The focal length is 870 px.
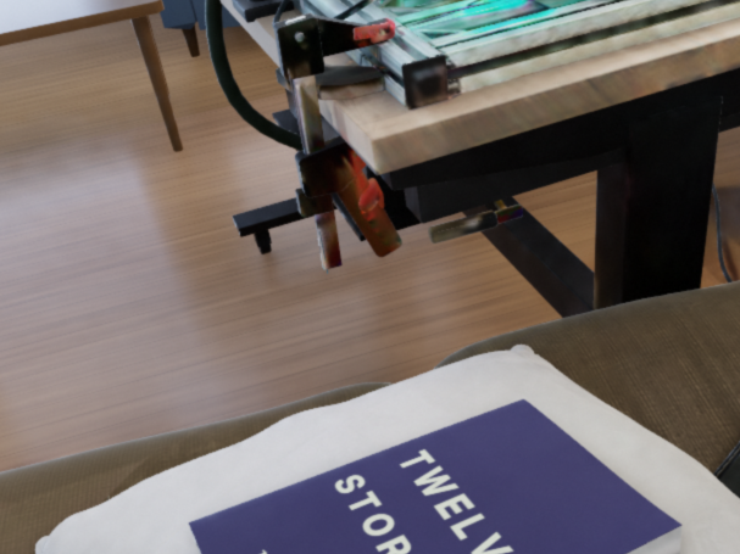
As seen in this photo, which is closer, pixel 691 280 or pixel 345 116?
pixel 345 116

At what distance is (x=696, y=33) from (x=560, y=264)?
0.40m

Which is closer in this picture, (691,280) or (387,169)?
(387,169)

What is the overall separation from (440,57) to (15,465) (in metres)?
1.17

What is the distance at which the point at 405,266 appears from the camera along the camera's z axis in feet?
6.19

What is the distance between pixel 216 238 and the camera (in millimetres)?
2104

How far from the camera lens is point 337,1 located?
0.88m

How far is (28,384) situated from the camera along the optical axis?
1.73 m

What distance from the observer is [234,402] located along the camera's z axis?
1.59 meters

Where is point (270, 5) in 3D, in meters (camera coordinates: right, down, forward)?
(-0.109, -0.296, 0.991)

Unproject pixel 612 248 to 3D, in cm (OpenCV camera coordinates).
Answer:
(25.2, -2.9, 90.3)

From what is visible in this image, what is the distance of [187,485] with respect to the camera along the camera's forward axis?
58.1cm

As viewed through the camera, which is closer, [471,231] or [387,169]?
[387,169]

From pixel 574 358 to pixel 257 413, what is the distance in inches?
11.81

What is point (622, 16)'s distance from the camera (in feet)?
2.52

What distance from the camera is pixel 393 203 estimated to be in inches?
49.82

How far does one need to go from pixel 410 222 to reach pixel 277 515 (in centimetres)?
81.1
